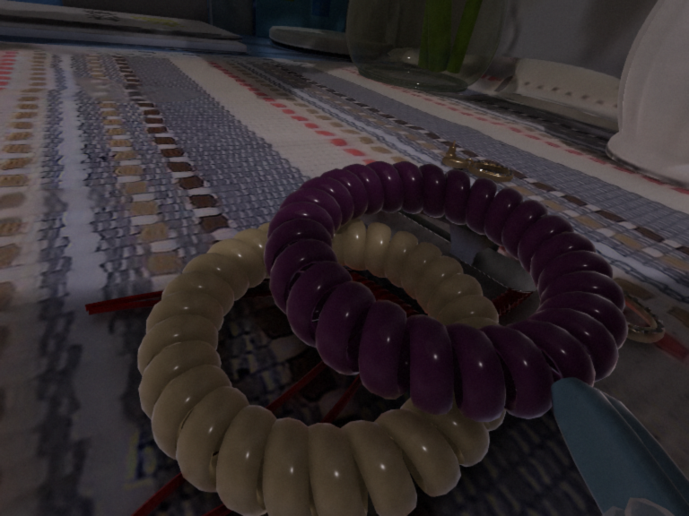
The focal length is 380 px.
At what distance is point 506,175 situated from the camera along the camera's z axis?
0.146 metres

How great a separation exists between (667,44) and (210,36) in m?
0.370

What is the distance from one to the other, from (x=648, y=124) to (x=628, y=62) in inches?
1.55

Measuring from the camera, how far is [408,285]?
0.067 meters

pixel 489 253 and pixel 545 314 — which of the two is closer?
pixel 545 314

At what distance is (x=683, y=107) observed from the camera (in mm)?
159

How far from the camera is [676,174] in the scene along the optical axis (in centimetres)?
17.0

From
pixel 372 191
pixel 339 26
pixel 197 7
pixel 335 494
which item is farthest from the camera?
pixel 339 26

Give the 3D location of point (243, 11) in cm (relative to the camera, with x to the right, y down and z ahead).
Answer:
(-14.0, -34.2, 51.8)

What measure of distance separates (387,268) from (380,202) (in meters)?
0.013

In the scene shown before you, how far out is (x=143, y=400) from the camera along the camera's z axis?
45mm

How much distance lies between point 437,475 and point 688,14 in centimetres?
21.1

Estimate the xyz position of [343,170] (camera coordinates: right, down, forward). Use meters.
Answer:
(0.000, -0.016, 0.069)

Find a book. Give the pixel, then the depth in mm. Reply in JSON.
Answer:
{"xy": [151, 27], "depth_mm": 353}

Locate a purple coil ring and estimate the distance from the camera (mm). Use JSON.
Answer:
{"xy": [321, 287], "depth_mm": 44}

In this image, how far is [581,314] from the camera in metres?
0.044

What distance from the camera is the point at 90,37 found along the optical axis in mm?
309

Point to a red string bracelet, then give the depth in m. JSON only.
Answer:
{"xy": [113, 303], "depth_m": 0.065}

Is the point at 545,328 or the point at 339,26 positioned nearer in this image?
the point at 545,328

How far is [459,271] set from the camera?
0.065 metres
